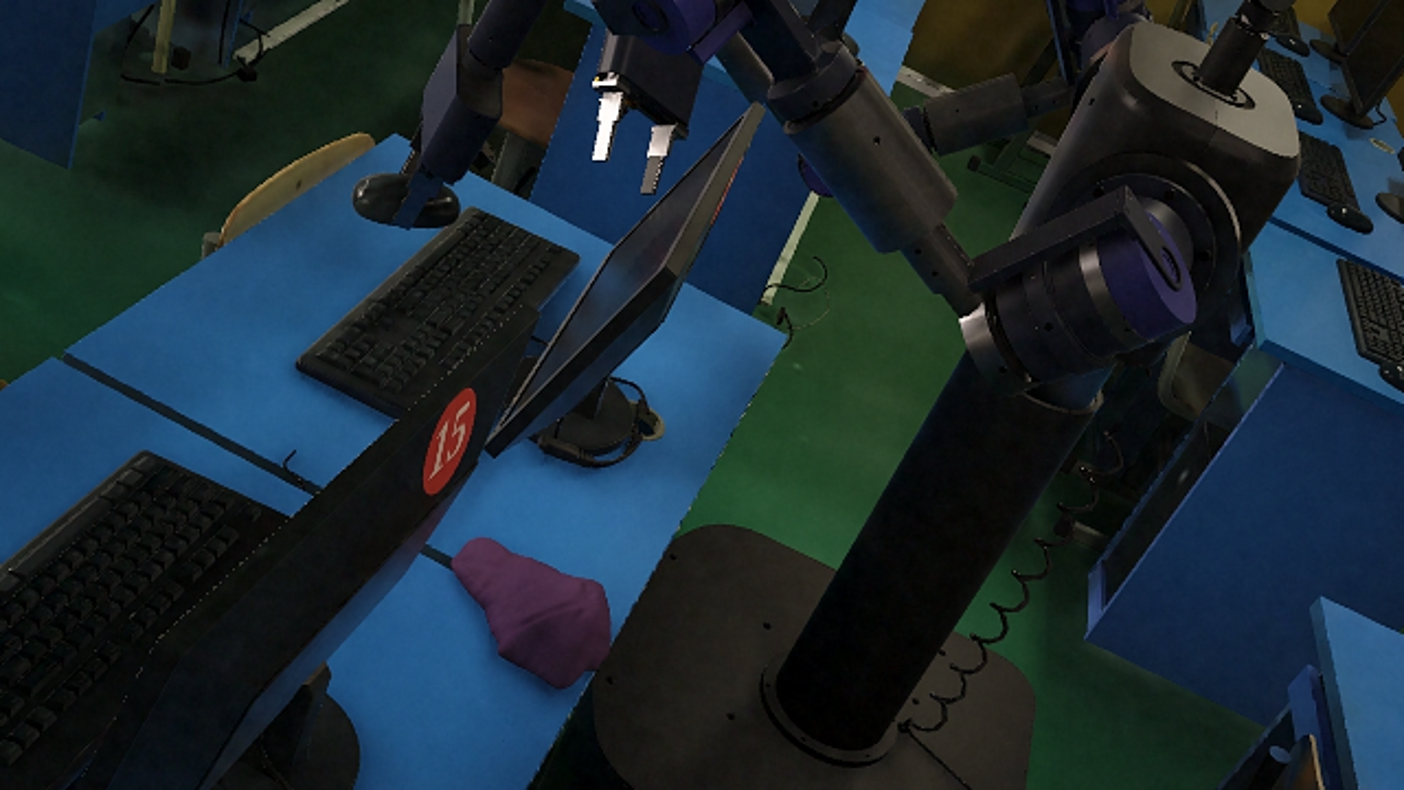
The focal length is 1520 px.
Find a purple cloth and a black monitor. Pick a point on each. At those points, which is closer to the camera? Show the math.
Purple cloth: at (553, 641), depth: about 134.6 cm
Black monitor: at (286, 630), depth: about 92.7 cm
Compare the depths: 92.7 < 134.6
Closer to the camera: black monitor
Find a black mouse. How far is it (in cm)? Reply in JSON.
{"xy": [369, 192], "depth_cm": 153.2}
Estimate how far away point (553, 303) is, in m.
1.874
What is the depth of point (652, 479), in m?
1.665
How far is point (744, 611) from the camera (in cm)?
209.9
